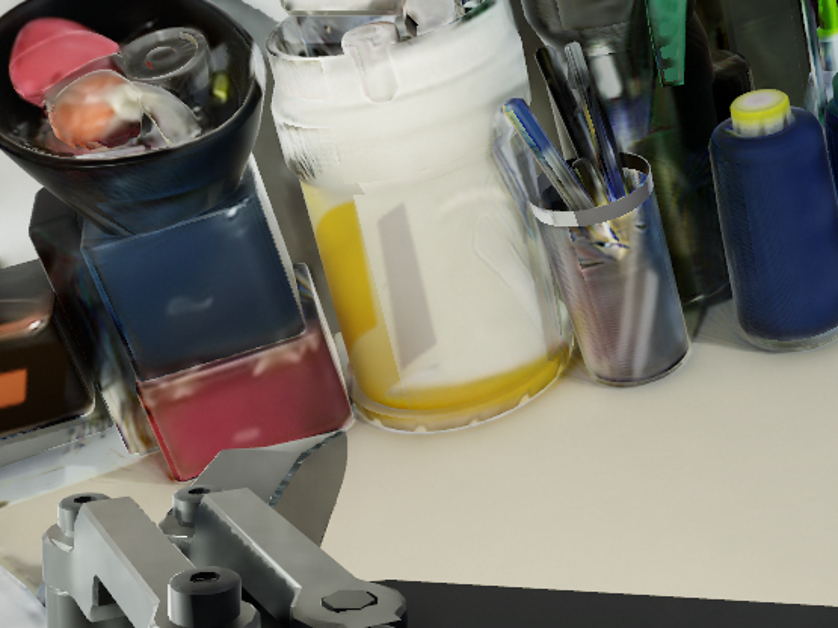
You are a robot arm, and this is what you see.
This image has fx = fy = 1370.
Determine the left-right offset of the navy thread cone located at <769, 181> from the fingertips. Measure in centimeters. right: 7.6 centimeters
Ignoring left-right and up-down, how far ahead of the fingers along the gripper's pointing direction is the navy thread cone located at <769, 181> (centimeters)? around 34.4 centimeters
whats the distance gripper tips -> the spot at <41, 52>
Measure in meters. around 0.438 meters
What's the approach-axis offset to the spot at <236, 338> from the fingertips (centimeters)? around 36.6 centimeters
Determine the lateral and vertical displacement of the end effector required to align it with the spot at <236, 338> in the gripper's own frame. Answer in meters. left: 0.159 meters and down: 0.063 meters
